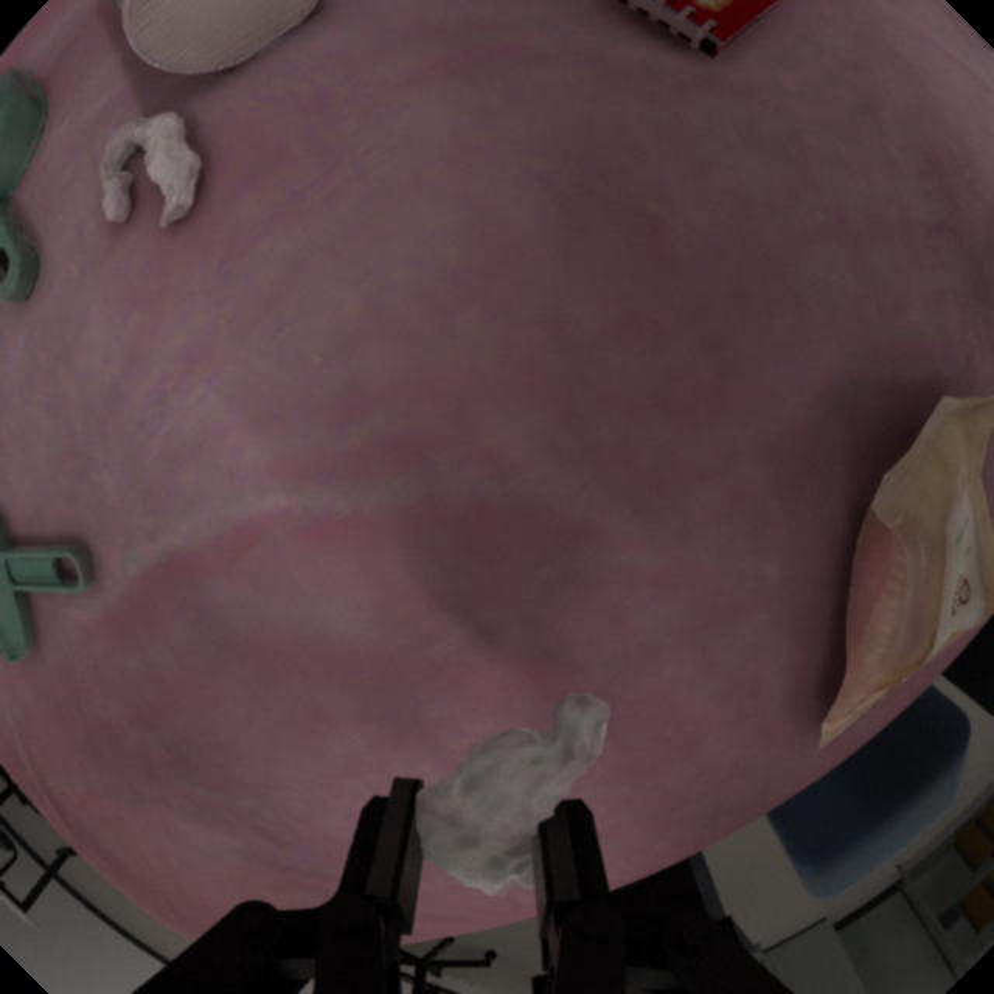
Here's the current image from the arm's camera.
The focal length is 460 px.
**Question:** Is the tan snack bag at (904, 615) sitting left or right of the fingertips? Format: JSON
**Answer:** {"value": "right"}

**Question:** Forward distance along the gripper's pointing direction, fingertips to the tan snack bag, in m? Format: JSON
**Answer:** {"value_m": 0.018}

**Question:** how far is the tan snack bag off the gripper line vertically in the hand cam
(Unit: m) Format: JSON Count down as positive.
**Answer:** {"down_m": -0.039}

